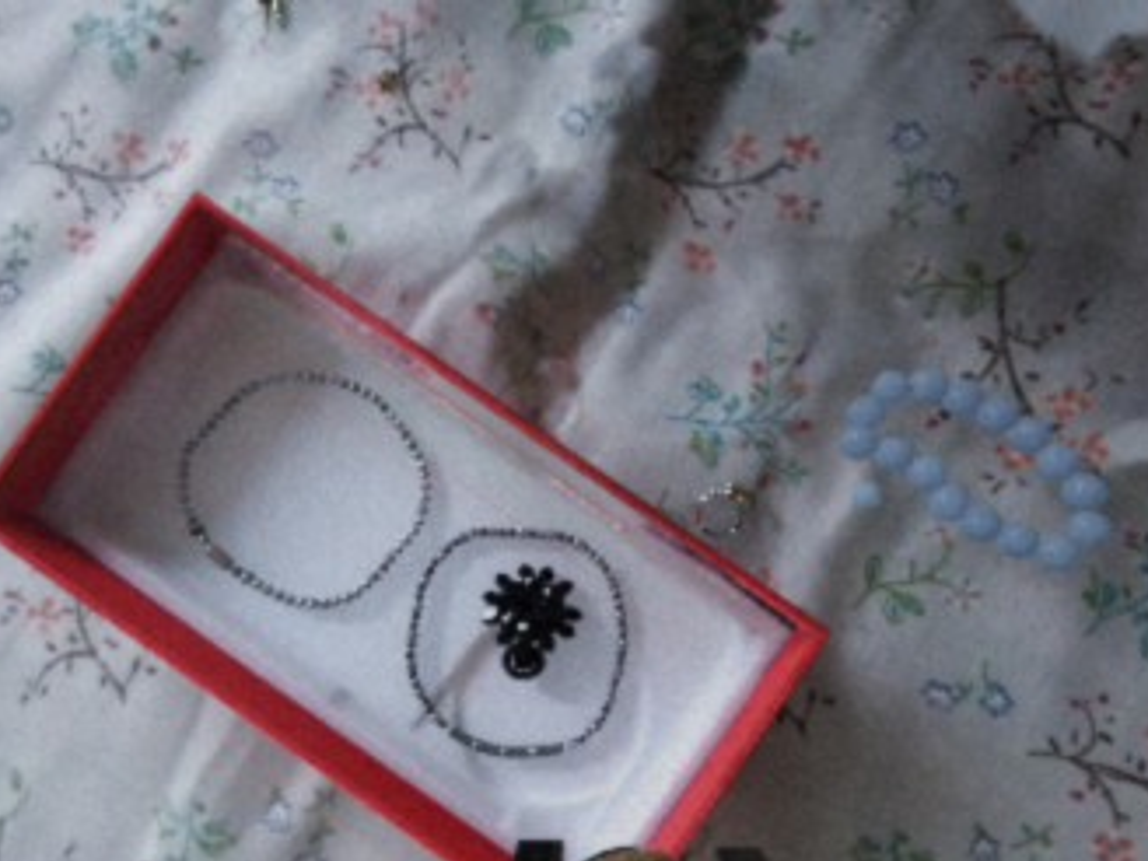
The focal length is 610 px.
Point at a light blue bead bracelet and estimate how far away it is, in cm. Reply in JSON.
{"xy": [985, 523], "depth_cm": 17.9}
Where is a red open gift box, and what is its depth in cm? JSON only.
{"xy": [313, 481], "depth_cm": 16.3}
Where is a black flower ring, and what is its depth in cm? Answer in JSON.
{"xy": [537, 614], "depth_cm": 15.1}
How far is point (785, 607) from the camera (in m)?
0.140
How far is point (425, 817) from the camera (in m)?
0.144
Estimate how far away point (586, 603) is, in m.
0.162
